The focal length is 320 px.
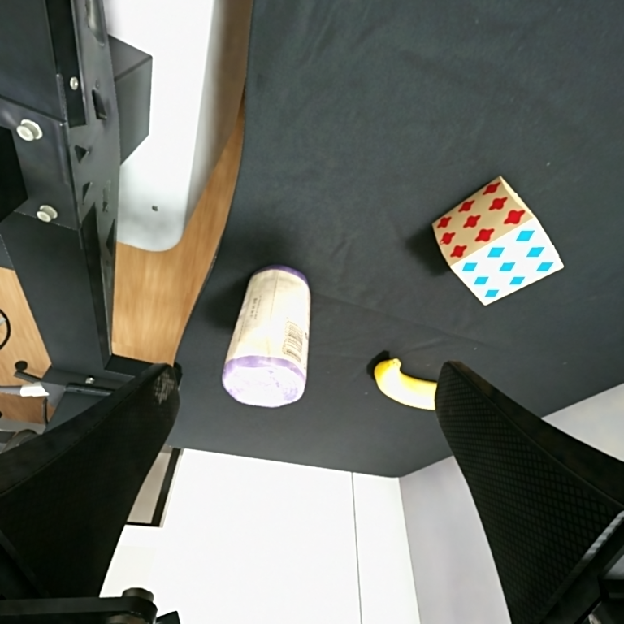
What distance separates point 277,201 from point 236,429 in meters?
0.48

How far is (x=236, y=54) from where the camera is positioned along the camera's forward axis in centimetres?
42.5

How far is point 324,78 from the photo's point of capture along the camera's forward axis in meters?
0.19

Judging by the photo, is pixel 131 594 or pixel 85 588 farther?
pixel 85 588

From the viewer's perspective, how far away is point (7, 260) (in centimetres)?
27.6

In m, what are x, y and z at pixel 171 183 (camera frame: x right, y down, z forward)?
(-0.159, -0.145, 0.359)

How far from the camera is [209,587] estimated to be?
1.879 feet

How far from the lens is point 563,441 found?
0.245 feet

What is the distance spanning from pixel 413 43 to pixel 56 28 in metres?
0.18

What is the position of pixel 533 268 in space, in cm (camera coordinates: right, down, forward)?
(15.7, -3.1, 22.5)

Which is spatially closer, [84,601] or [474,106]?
[84,601]

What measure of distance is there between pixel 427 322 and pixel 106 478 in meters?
0.33

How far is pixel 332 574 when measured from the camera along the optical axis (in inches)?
25.92

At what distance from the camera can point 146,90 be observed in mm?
279

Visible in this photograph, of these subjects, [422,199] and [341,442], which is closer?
[422,199]

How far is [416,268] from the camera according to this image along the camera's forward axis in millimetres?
299

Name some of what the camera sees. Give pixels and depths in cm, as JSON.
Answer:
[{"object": "patterned cube", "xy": [505, 243], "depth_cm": 21.0}, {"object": "yellow banana", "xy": [416, 388], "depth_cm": 42.7}]

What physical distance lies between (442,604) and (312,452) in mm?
379
